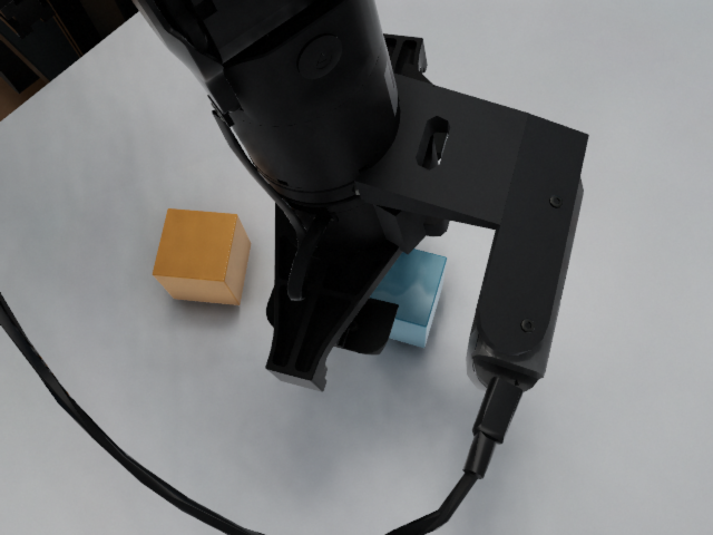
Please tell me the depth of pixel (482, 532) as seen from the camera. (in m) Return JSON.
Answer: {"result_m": 0.364}
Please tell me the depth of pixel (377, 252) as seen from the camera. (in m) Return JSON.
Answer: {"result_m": 0.289}
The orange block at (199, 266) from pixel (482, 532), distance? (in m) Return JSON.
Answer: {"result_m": 0.201}
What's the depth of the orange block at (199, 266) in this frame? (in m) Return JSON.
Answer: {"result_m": 0.385}
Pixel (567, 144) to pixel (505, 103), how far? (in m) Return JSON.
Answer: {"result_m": 0.214}
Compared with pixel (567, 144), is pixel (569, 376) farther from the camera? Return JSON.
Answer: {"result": true}
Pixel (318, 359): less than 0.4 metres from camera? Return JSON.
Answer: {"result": true}
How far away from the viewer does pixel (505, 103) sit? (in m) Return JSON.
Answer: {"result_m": 0.458}
